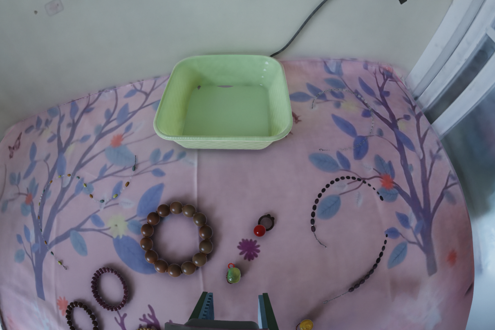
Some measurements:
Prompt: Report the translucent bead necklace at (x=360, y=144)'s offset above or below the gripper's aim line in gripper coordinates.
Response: Up 14.6 cm.

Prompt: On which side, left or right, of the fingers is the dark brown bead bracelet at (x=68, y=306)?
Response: Left.

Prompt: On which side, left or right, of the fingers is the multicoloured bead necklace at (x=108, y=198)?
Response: Left.

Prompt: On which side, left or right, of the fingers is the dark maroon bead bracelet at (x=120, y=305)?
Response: Left.

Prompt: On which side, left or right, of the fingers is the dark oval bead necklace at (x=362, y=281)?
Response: Right.

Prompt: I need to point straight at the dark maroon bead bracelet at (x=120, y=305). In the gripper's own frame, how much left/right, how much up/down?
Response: Left 14.4 cm, down 6.5 cm.

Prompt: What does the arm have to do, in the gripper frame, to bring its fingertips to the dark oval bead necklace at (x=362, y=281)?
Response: Right 15.4 cm, down 3.9 cm, forward 8.2 cm.

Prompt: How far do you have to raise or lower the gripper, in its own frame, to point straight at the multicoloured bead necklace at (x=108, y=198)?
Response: Up 6.3 cm.

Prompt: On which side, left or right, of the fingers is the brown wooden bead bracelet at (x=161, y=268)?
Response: Left.

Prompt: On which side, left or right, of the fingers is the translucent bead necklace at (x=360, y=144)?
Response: Right.

